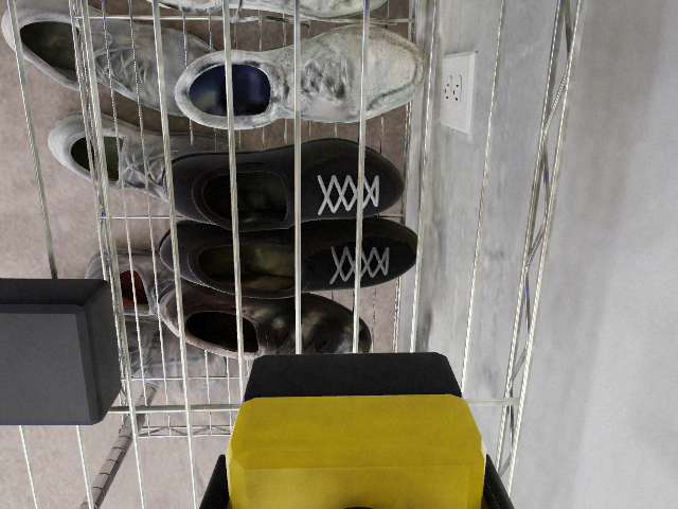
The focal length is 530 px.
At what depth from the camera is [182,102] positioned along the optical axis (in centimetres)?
55.6

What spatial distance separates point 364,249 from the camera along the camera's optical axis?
0.64 metres

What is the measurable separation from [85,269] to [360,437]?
2.733 ft

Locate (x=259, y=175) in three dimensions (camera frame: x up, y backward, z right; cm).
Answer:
(9.6, -65.1, -9.8)

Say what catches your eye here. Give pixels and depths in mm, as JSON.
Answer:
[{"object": "wire rack", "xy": [137, 409], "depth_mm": 292}]

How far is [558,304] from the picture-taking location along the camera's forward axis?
0.34 meters

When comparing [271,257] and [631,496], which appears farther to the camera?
[271,257]

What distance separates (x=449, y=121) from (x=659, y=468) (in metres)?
0.41

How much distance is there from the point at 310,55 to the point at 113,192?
0.43 m

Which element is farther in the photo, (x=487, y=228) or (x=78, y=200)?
(x=78, y=200)

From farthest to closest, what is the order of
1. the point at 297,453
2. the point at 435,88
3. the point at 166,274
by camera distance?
the point at 166,274, the point at 435,88, the point at 297,453

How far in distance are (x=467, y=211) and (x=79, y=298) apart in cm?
39.6

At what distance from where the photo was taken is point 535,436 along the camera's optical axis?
0.39m

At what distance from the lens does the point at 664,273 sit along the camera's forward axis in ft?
0.79

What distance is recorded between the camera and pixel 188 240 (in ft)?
2.04

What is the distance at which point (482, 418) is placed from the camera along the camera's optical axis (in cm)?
51.0

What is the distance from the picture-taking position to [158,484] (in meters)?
1.01

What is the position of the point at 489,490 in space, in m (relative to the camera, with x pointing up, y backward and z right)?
(-0.069, -0.156, 0.044)
